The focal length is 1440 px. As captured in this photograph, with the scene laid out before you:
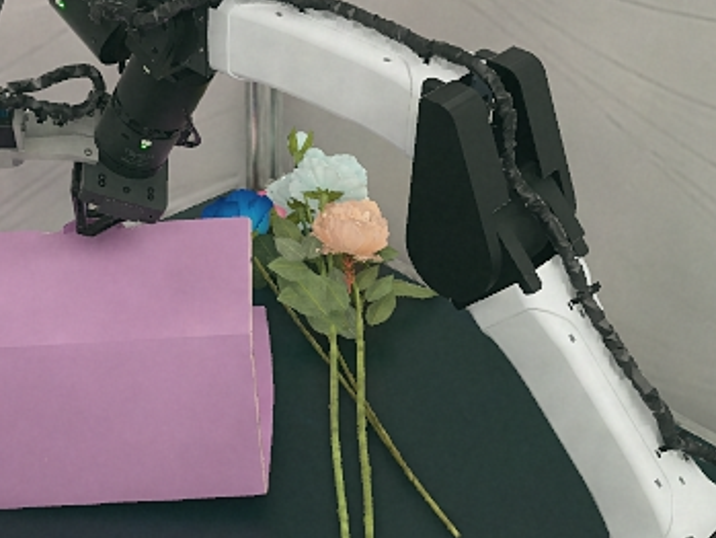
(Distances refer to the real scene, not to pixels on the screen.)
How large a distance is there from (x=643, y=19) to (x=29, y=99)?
1.608ft

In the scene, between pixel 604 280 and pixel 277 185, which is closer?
pixel 604 280

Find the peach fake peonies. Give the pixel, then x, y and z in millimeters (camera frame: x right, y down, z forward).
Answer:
(323, 300), at (-32, 29, 1306)

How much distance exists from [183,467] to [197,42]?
0.338 metres

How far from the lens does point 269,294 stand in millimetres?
1377

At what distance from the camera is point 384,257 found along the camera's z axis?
4.455 ft

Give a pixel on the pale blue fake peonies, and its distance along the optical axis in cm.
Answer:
(341, 181), 138.4 cm

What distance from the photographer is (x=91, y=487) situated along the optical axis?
110.1cm

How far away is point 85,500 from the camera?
1106 mm

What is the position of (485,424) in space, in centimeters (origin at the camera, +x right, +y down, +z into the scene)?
(10.8, 13.1, 122.0)

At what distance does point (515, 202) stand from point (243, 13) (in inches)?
8.31

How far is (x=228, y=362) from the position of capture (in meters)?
1.065

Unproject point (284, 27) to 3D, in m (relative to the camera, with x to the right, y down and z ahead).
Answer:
(-0.046, -0.148, 0.902)

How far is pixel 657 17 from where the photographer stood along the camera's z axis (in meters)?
1.169

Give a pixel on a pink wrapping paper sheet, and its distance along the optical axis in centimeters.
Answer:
(97, 370), 106.3 centimeters

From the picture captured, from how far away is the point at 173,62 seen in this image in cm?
97.7

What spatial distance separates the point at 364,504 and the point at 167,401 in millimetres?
180

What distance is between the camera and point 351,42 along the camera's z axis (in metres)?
0.882
